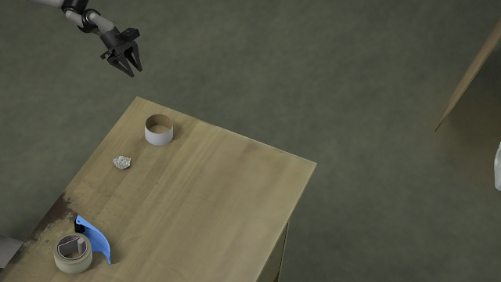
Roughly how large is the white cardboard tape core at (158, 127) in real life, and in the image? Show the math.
True span ≈ 9.5 cm
Edge pixels: (158, 113), (158, 145)
Span in the image = 145 - 113 = 32 px
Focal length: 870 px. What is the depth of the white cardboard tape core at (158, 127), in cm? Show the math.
Distance = focal length * true span / span in the image = 870 * 9.5 / 32 = 258.3 cm
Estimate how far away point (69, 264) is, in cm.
214.4
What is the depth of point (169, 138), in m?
2.487
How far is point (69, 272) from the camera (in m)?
2.171
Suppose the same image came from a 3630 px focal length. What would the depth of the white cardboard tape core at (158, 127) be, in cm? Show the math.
Distance = focal length * true span / span in the image = 3630 * 9.5 / 32 = 1077.7 cm
